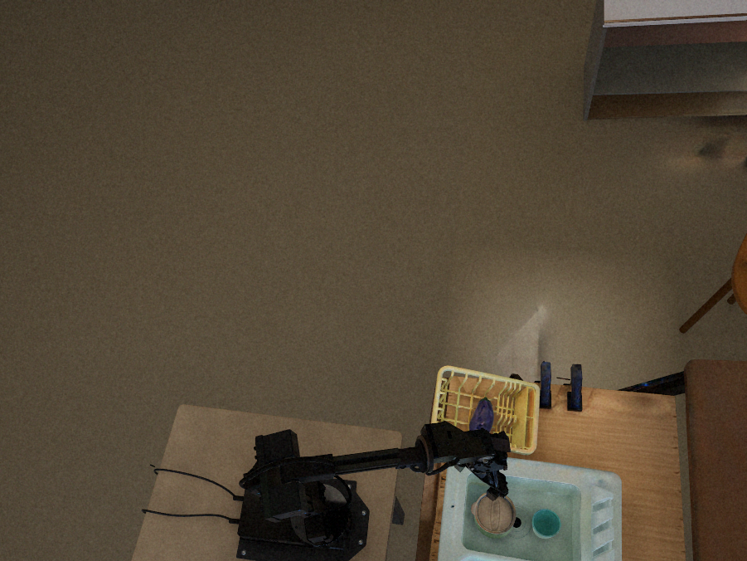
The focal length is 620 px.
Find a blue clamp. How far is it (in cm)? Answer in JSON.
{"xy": [576, 392], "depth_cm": 108.0}
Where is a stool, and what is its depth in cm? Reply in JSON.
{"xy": [739, 279], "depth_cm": 145.1}
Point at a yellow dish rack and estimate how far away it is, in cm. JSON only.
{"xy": [521, 440], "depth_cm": 105.0}
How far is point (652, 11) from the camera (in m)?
1.94
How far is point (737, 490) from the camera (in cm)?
89.8
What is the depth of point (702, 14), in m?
1.89
